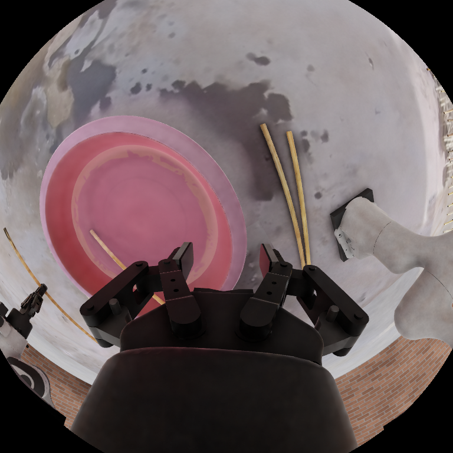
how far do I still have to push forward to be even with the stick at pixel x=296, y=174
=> 275 millimeters
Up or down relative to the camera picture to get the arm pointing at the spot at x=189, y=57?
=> Up
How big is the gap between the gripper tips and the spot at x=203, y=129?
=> 307 millimeters
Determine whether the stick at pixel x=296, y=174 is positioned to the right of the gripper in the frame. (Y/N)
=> Y
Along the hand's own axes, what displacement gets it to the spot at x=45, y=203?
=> Left: 398 millimeters; up: 48 millimeters; forward: 93 millimeters
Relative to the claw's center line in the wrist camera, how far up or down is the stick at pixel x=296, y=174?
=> Up: 77 millimeters
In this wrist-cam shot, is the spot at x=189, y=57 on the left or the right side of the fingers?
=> Left
